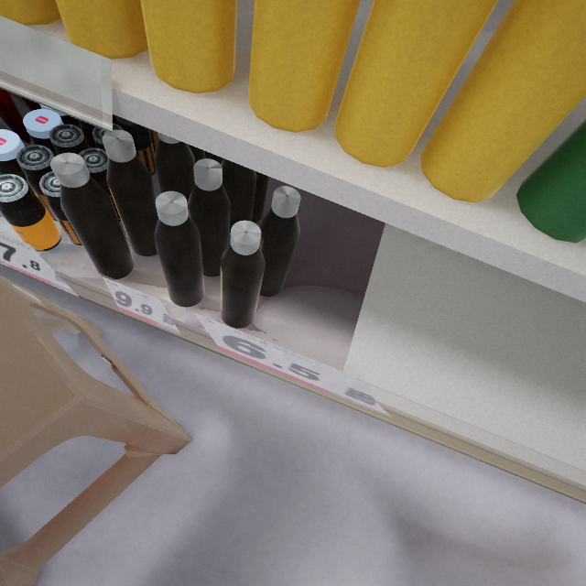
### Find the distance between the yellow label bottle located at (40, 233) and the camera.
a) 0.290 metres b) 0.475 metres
b

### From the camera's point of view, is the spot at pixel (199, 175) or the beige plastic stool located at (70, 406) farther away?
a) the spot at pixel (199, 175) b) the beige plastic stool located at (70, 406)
a

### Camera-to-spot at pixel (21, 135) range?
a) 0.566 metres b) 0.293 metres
a

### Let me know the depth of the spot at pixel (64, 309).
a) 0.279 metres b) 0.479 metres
b

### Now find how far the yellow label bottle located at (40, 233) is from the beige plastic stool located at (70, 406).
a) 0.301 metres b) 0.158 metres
a

